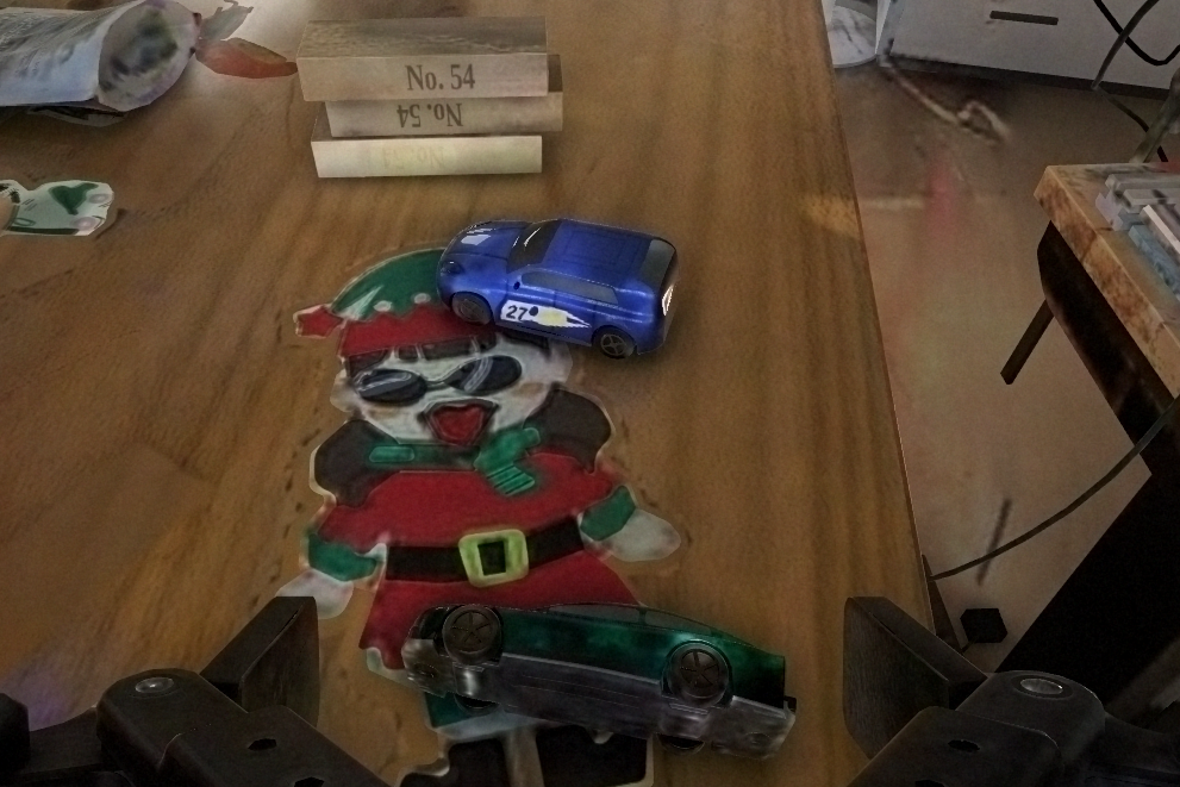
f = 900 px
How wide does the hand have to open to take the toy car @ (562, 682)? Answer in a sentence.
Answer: The toy car @ (562, 682) has a width of 26mm.
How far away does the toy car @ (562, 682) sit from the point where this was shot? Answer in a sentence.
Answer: The z-distance from the camera to the toy car @ (562, 682) is 162mm.
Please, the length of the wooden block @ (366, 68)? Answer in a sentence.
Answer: A ruler laid along the wooden block @ (366, 68) would read about 75mm.
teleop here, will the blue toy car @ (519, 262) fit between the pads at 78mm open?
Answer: yes
